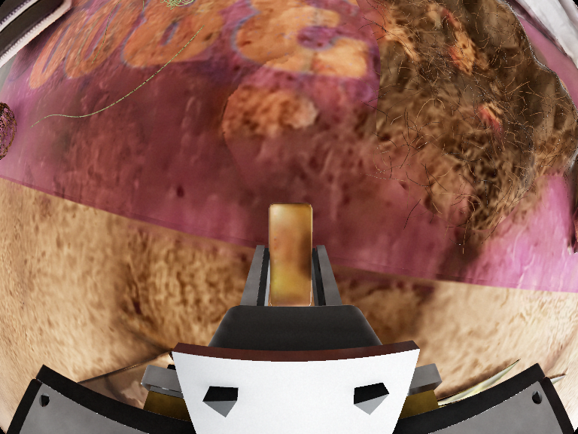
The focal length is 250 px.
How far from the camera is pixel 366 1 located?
0.20m

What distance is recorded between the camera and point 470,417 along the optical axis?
0.106 ft

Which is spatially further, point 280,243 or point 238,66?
point 238,66

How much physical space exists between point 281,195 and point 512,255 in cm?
25.8

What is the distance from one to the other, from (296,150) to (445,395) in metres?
0.31

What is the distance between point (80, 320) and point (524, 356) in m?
0.59

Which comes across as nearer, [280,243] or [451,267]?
[280,243]

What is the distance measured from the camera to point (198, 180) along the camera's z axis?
0.681 ft

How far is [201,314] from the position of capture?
0.674ft

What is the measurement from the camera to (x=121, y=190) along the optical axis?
21.3 cm

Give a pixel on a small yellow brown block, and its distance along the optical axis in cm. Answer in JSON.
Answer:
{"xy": [292, 235], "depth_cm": 11.9}

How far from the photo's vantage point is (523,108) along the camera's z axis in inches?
7.01

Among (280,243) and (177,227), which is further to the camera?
(177,227)

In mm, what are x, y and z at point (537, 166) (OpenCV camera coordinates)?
(297, -61, 182)

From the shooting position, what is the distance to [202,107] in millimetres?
209

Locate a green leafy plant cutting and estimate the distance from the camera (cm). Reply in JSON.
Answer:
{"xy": [459, 394], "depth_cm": 17.8}

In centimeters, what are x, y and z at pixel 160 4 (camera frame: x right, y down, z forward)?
(-17.9, -29.6, 21.9)

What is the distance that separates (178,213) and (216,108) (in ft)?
0.34

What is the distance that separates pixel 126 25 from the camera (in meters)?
0.22
